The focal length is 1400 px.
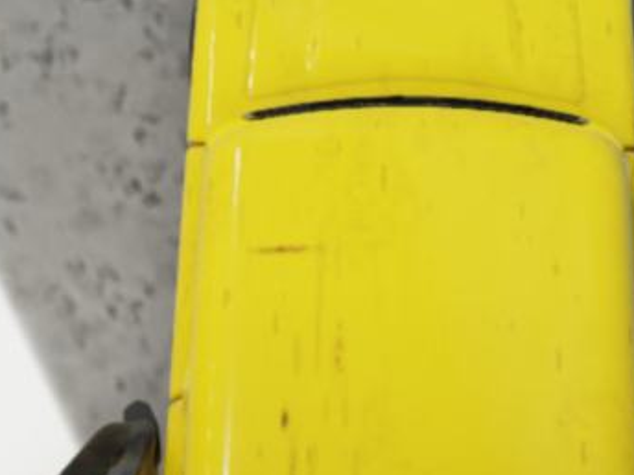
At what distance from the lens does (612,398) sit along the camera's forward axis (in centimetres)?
10.0

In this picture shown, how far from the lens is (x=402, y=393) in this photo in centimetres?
10.0

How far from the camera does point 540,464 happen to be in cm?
9.8

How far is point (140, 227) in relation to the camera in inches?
5.96

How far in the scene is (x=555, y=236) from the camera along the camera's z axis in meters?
0.104

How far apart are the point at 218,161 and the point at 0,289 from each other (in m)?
0.050

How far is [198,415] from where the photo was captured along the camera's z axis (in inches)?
4.00

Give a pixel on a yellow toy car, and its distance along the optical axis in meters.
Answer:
(434, 356), 0.101 meters

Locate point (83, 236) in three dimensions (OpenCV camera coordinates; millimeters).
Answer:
(-25, 0, 152)

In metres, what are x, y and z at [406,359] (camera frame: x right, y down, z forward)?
(0.007, 0.009, 0.101)

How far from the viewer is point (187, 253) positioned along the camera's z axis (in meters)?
0.120

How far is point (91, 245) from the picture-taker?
15.1 cm
